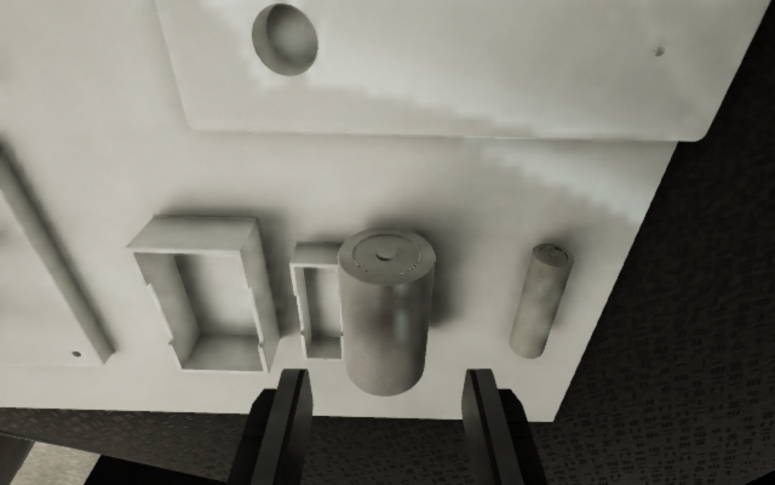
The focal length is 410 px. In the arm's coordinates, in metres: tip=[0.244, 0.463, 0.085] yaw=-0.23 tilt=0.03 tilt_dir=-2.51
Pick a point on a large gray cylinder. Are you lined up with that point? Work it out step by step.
Large gray cylinder: pixel (401, 270)
Going straight down, the gripper lands at: (388, 341)
Offset right in the image ≈ 0.004 m
Offset up in the image ≈ 0.025 m
Image right, in the arm's axes = (cos(yaw), sin(yaw)) = (cos(-0.23), sin(-0.23)) = (0.974, -0.228)
Image up, in the arm's axes = (-sin(yaw), cos(yaw)) = (0.228, 0.974)
Move = offset right × image right + offset up × image up = 0.004 × (0.974, -0.228) + 0.025 × (0.228, 0.974) = (0.010, 0.023) m
Goal = tip + move = (0.244, 0.463) + (0.010, 0.023) = (0.254, 0.486) m
Distance to move = √(0.010² + 0.023²) = 0.025 m
Lined up (within 0.02 m)? 0.025 ≥ 0.02, so no
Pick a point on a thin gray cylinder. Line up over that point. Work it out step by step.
Thin gray cylinder: pixel (524, 338)
Going straight down, the gripper lands at: (388, 341)
Offset right in the image ≈ 0.056 m
Offset up in the image ≈ -0.020 m
Image right, in the arm's axes = (cos(yaw), sin(yaw)) = (cos(-0.23), sin(-0.23)) = (0.974, -0.228)
Image up, in the arm's axes = (-sin(yaw), cos(yaw)) = (0.228, 0.974)
Move = offset right × image right + offset up × image up = 0.056 × (0.974, -0.228) + (-0.020) × (0.228, 0.974) = (0.050, -0.032) m
Goal = tip + move = (0.244, 0.463) + (0.050, -0.032) = (0.294, 0.431) m
Distance to move = √(0.050² + (-0.032)²) = 0.059 m
Lined up before the move (within 0.02 m)? 0.059 ≥ 0.02, so no
